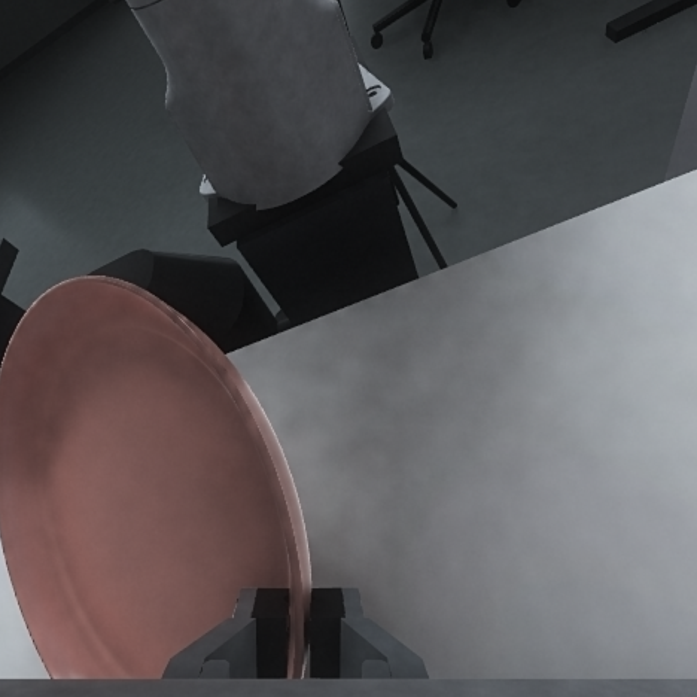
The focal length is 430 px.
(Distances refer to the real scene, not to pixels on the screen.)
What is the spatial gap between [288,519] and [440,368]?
0.157m

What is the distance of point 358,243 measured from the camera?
41.1cm

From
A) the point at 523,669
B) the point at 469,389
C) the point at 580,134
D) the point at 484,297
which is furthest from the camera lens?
the point at 580,134

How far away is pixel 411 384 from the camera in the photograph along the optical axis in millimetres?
247

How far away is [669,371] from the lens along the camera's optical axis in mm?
207

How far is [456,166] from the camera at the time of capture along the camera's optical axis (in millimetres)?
1549

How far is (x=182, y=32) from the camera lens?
0.288 m

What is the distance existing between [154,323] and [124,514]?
0.091 meters

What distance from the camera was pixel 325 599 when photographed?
0.115 m

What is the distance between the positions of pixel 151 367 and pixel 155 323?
2.0 cm

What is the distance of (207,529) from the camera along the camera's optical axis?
0.500ft

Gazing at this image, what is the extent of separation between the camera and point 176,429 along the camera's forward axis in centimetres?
16.0

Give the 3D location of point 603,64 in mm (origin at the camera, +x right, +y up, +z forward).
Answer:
(797, 879, 1569)

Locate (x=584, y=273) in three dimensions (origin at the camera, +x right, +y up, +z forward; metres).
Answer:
(0.125, 0.038, 0.252)

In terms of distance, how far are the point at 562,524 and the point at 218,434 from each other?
0.147 metres

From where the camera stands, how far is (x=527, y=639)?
16.3 cm

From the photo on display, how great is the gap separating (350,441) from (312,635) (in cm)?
13.5

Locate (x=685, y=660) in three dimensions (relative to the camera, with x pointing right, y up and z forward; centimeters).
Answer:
(11.5, -10.8, 14.8)

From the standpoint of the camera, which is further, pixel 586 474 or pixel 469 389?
pixel 469 389

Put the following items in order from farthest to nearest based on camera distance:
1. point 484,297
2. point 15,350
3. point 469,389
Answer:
point 484,297
point 469,389
point 15,350

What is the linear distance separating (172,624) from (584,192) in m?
1.429

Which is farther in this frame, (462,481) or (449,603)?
(462,481)

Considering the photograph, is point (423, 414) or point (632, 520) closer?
point (632, 520)
